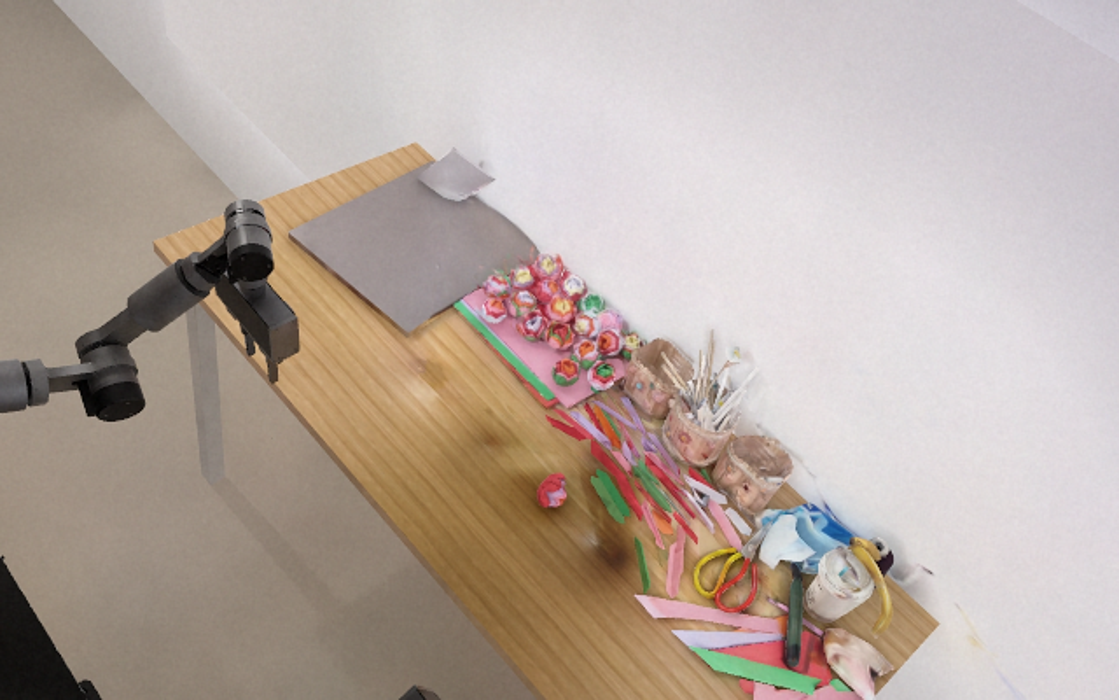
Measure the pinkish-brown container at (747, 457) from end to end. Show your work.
Physical size ≈ 12.1 cm
Edge pixels: (728, 496), (774, 442)
Apparent size = √((774 − 728)² + (496 − 442)²) = 71 px
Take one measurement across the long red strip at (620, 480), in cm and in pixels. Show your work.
Physical size ≈ 16.2 cm
Edge pixels: (591, 439), (643, 513)
Apparent size = √((643 − 591)² + (513 − 439)²) = 90 px
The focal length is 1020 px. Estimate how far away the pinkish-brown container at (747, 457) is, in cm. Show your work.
Depth = focal length × physical size ÷ apparent size = 1020 × 12.1 ÷ 71 = 173.8 cm
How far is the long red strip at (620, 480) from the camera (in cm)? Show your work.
Depth = focal length × physical size ÷ apparent size = 1020 × 16.2 ÷ 90 = 183.6 cm
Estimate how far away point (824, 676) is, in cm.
157.4
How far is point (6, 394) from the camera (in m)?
1.265
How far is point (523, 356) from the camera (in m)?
1.863
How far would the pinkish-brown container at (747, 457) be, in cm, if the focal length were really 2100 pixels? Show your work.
Depth = focal length × physical size ÷ apparent size = 2100 × 12.1 ÷ 71 = 357.9 cm
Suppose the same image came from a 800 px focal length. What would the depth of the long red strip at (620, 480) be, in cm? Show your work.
Depth = focal length × physical size ÷ apparent size = 800 × 16.2 ÷ 90 = 144.0 cm
